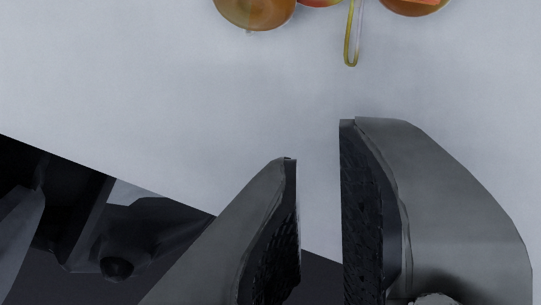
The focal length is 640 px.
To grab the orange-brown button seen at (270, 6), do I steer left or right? left
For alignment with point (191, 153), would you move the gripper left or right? left
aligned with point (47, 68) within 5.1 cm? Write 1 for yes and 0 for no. 0
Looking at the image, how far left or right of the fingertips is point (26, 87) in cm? left by 8.0
